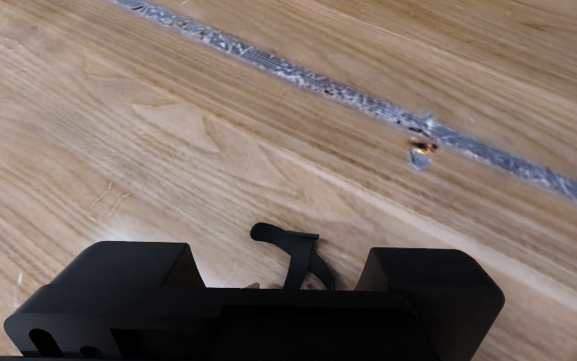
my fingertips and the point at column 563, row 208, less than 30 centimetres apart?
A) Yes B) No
A
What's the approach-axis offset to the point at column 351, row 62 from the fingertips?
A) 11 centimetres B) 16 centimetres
B
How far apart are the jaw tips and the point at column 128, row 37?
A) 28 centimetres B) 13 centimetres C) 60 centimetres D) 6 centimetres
A
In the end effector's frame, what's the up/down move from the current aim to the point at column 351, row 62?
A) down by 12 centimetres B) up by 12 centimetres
B
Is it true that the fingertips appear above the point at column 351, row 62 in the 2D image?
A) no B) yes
A
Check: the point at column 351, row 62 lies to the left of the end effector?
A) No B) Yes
A
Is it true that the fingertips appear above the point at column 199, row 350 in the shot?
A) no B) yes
B
